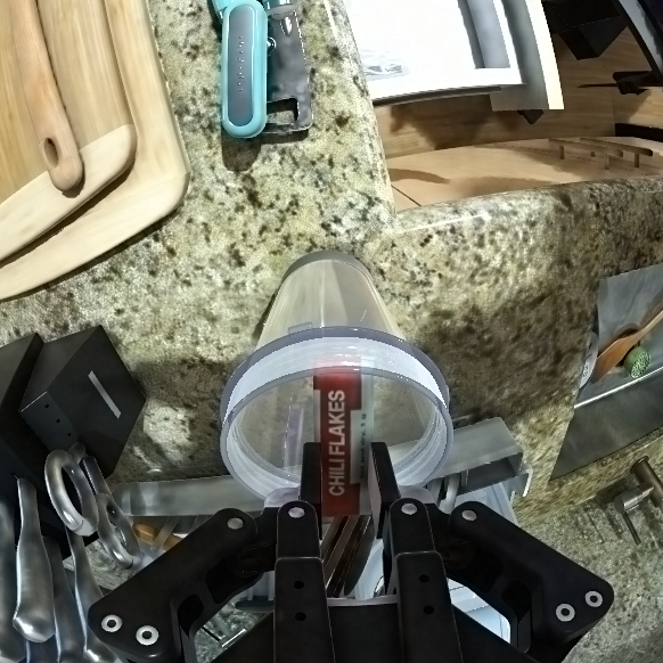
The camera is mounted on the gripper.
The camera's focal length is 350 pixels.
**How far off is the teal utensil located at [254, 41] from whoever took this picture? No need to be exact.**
Roughly 0.14 m.

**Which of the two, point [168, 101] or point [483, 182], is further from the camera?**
The farther one is point [483, 182].

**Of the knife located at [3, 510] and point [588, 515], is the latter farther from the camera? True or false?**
True

